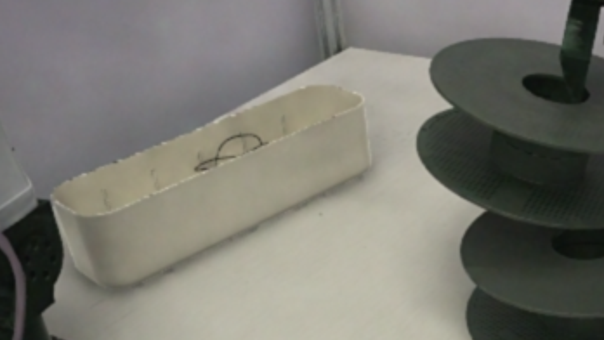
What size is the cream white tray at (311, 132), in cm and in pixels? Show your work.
True size ≈ 32.8 cm
Edge pixels: (68, 245), (367, 127)
Size in pixels = √((367 − 68)² + (245 − 127)²) = 321 px
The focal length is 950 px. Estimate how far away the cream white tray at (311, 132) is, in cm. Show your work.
Distance from the camera = focal length × true size / size in pixels = 950 × 32.8 / 321 = 97.1 cm
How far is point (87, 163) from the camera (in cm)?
117.4
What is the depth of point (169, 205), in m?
0.885
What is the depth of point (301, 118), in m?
1.089
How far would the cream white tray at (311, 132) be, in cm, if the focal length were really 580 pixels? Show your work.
Distance from the camera = focal length × true size / size in pixels = 580 × 32.8 / 321 = 59.3 cm
